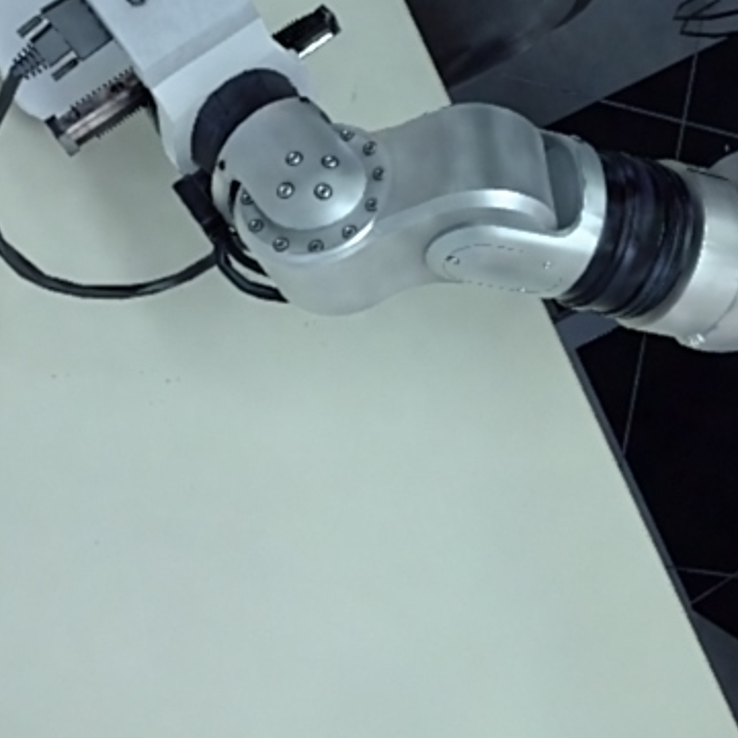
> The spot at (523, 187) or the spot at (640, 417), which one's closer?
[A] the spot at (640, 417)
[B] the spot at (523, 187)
[B] the spot at (523, 187)
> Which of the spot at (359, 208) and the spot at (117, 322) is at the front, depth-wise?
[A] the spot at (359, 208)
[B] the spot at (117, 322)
[A] the spot at (359, 208)
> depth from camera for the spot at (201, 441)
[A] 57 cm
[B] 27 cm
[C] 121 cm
[A] 57 cm
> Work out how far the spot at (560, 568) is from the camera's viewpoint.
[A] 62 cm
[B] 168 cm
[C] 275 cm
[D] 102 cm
[A] 62 cm
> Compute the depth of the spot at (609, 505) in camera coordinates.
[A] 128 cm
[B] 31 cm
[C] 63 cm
[C] 63 cm
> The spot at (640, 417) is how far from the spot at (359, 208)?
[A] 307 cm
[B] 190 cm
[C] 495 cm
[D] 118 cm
[D] 118 cm
